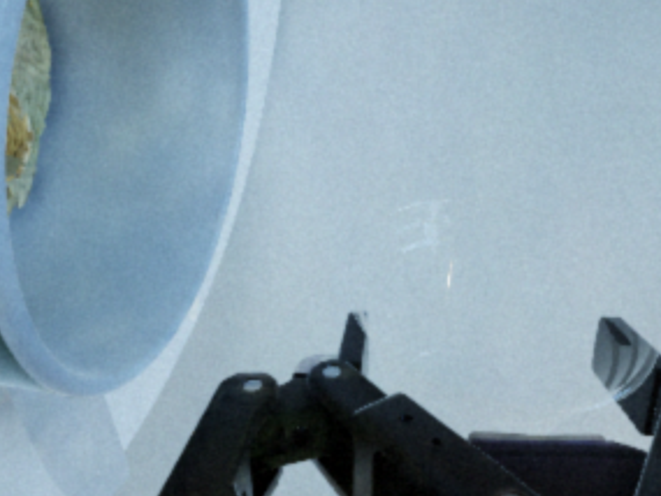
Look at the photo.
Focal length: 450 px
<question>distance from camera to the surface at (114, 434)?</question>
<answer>21.9 cm</answer>
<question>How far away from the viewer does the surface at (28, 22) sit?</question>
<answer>14.4 cm</answer>
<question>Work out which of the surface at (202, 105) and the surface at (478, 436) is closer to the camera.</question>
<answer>the surface at (478, 436)</answer>
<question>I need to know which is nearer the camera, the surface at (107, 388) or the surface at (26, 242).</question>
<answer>the surface at (107, 388)</answer>
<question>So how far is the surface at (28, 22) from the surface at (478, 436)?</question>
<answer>16.5 cm</answer>
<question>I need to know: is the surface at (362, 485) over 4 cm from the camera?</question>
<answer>yes</answer>
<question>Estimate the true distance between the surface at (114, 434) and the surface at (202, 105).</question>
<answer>15.3 cm</answer>
